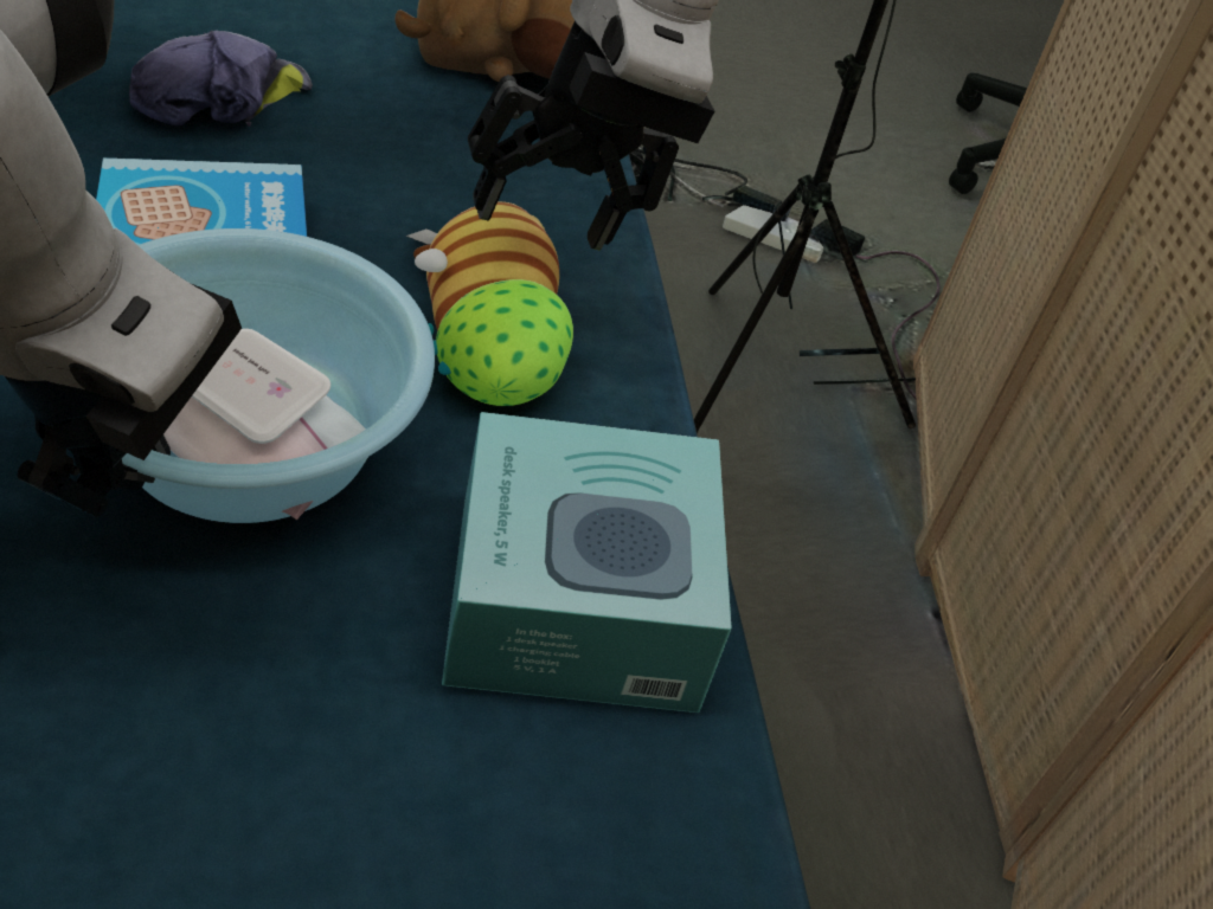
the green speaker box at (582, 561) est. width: 16.5 cm
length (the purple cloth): 16.8 cm
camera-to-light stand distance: 186.8 cm
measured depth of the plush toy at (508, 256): 97.9 cm
